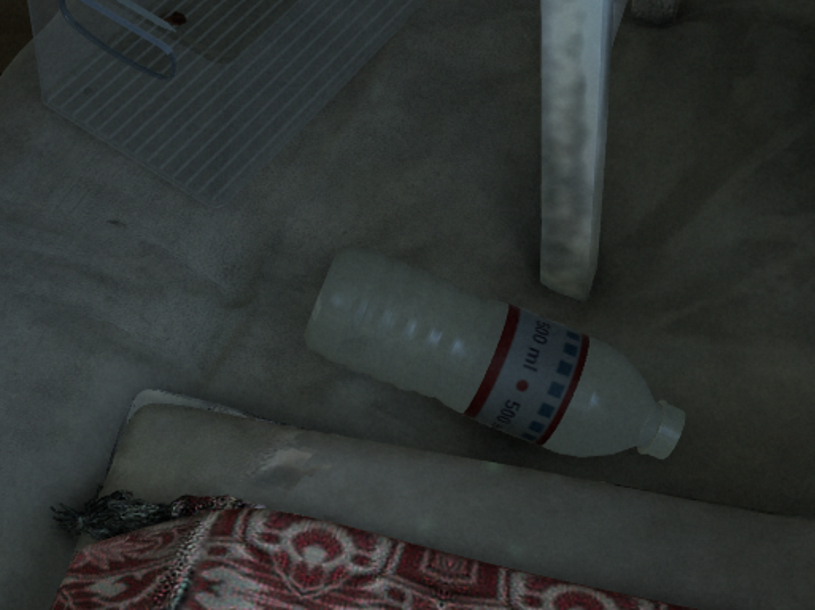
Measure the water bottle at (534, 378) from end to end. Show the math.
True span ≈ 19.0 cm
Endpoints: (319, 292), (657, 427)
Span in pixels = √((657 − 319)² + (427 − 292)²) = 364 px
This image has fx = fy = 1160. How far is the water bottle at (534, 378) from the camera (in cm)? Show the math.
Depth = focal length × true span ÷ span in pixels = 1160 × 19.0 ÷ 364 = 60.5 cm
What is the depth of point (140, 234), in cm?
69.7
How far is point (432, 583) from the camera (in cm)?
47.6
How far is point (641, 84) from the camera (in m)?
0.752
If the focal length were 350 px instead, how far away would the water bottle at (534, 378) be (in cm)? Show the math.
Depth = focal length × true span ÷ span in pixels = 350 × 19.0 ÷ 364 = 18.3 cm
